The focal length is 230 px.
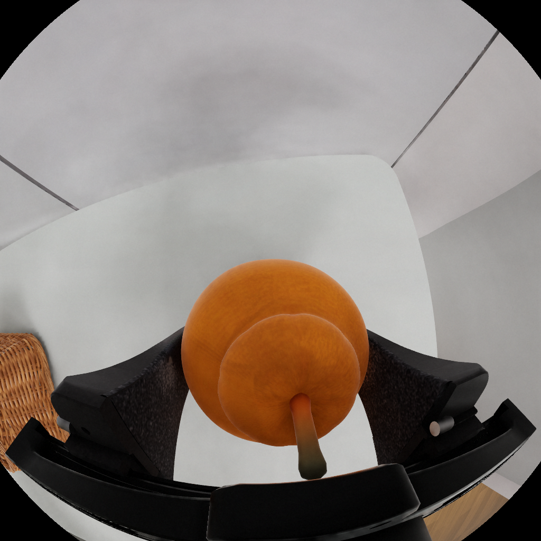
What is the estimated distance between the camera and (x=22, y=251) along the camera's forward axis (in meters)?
0.171

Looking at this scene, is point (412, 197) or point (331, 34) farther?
point (412, 197)

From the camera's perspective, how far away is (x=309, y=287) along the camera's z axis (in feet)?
0.244

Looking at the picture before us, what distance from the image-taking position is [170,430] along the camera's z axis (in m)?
0.064

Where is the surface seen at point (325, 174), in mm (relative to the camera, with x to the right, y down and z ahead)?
(52, -92, 201)

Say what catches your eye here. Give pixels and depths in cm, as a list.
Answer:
- orange produce (261, 336): 5.4 cm

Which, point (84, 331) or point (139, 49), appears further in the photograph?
point (84, 331)

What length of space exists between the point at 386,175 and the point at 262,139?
0.438 feet

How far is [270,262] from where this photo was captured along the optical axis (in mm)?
87

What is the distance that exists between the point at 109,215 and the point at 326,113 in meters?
0.224

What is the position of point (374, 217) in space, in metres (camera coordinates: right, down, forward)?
(0.098, -0.050, 0.197)

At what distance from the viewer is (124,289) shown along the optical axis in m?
0.175

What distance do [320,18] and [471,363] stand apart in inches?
7.02

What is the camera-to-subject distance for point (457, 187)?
177 mm

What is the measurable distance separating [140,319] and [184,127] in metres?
0.164

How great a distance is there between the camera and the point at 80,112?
0.299 feet

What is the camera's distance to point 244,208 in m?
0.191

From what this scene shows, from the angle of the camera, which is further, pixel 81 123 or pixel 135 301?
pixel 135 301
